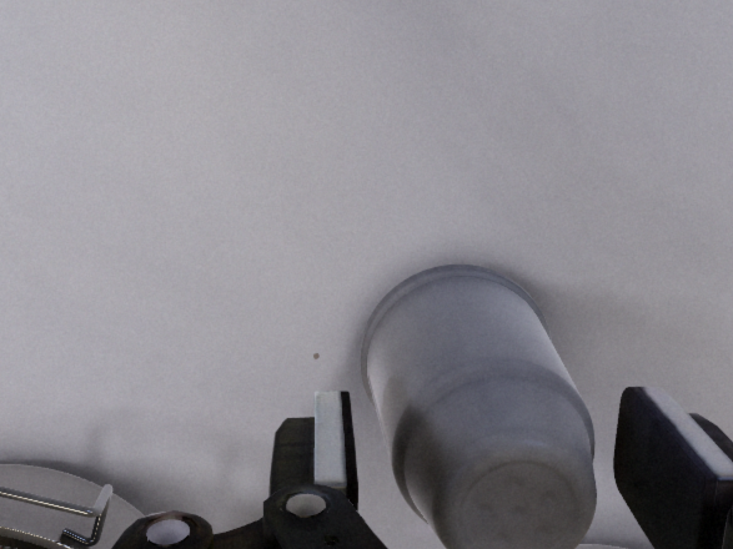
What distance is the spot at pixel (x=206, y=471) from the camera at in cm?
Around 21.9 cm.
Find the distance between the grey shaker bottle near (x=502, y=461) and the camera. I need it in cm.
Around 14.2 cm.
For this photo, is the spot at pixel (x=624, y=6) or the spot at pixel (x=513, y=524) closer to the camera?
The spot at pixel (x=513, y=524).
